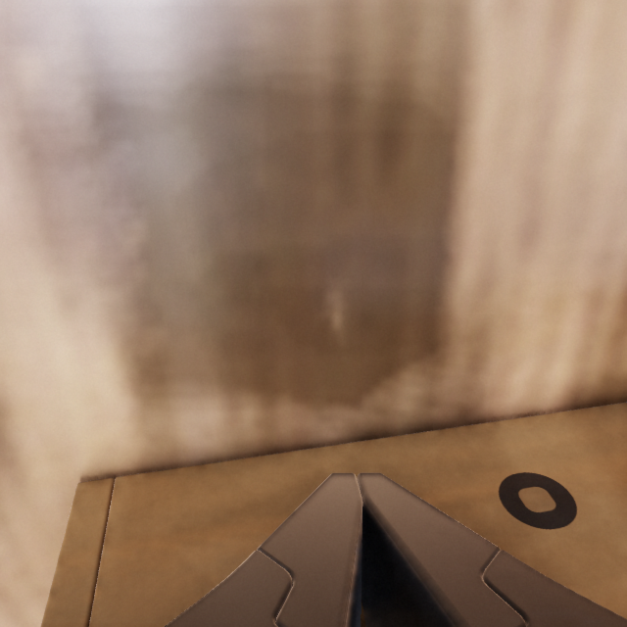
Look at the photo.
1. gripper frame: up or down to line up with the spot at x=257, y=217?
Up
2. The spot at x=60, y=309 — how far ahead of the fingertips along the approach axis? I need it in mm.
7 mm
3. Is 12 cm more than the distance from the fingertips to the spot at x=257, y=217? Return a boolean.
True
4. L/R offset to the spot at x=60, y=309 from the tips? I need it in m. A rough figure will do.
Left by 0.05 m
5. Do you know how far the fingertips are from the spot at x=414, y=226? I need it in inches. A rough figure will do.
2 in
